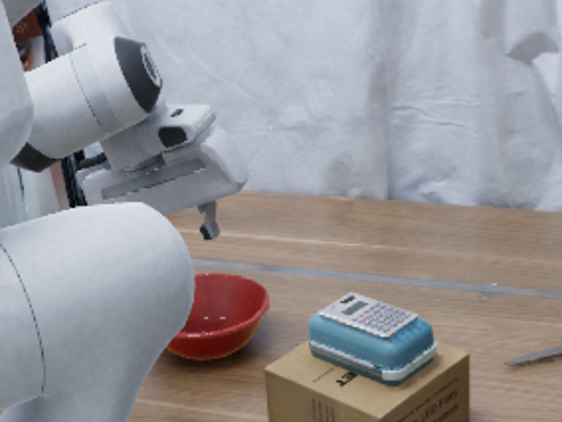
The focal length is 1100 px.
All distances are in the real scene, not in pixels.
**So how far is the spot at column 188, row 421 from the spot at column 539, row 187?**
Roughly 0.73 metres.

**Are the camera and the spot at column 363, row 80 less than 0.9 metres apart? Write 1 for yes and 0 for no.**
0

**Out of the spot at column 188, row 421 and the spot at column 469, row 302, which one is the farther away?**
The spot at column 469, row 302 is deeper.

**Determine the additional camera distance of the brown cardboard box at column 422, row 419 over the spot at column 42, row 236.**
That's about 0.42 metres.

